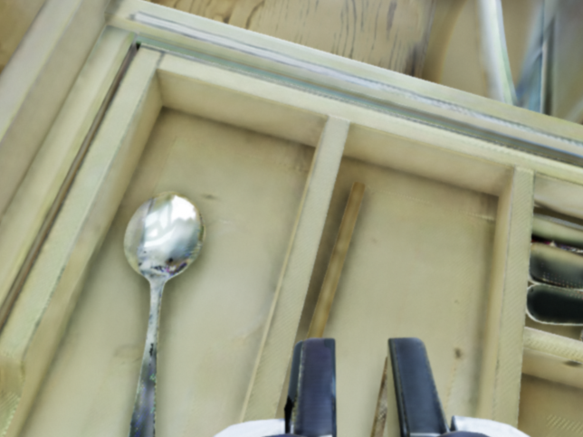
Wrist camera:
Looking at this photo, what's the depth of the brown wooden chopstick at (320, 309)? Reply in plain English.
Looks like 290 mm.
Looking at this photo, what's the depth of the silver spoon at (180, 226)? Reply in plain English.
Looks like 299 mm.
Looking at this photo, what's the depth of the spot at pixel (4, 337)? Reply in plain English.
Looks like 250 mm.
Looking at this photo, what's the depth of the spot at pixel (434, 318)? Reply in plain English.
Looks like 300 mm.
Looking at this photo, what's the depth of the spot at pixel (228, 103)? Reply in plain English.
Looks like 321 mm.
Looking at this photo, what's the depth of the spot at pixel (487, 121)? Reply in plain English.
Looks like 315 mm.
Which is closer: the spot at pixel (141, 377), the spot at pixel (17, 41)? Reply in plain English.
It looks like the spot at pixel (141, 377) is nearer.
